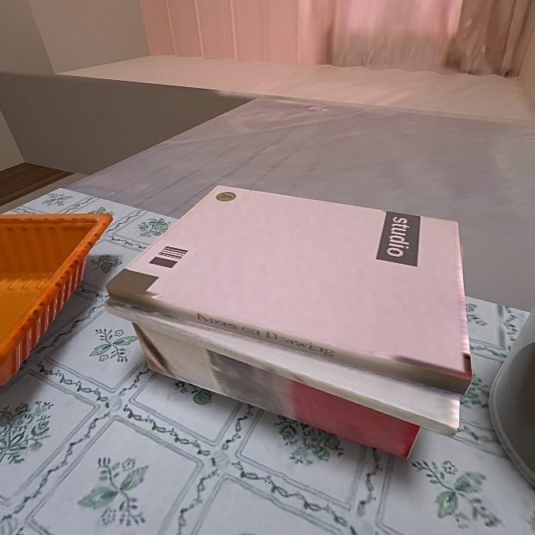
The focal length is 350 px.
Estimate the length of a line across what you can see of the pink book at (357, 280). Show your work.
Real size ≈ 23.3 cm
Edges: (167, 229), (466, 310)
Size in the image = sqrt((466 - 167)^2 + (310 - 229)^2) = 310 px
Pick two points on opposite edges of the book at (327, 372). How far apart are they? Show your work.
Real size ≈ 23.2 cm
Edges: (107, 299), (459, 417)
Size in the image = sqrt((459 - 107)^2 + (417 - 299)^2) = 371 px
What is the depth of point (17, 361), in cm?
29.0
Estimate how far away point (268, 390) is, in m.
0.254
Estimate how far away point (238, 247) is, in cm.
27.7
